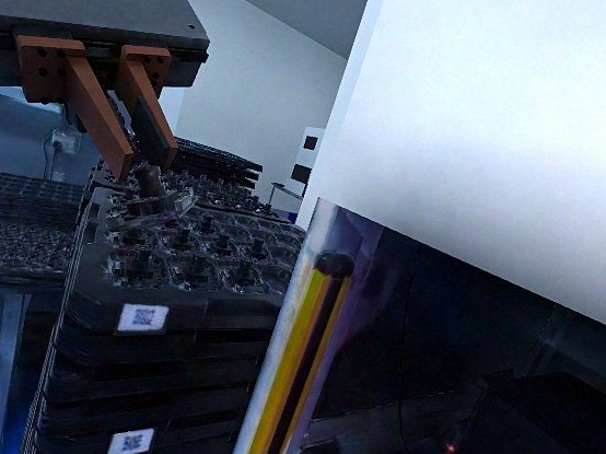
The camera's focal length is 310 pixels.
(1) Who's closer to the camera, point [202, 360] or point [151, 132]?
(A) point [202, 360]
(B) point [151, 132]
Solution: B
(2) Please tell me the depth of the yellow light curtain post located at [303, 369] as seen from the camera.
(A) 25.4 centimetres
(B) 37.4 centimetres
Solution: A
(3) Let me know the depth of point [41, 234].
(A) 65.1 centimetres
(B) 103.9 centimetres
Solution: B
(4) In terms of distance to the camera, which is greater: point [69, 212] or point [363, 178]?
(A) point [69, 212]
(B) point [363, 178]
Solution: A
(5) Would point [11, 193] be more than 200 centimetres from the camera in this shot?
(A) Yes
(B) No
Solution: B
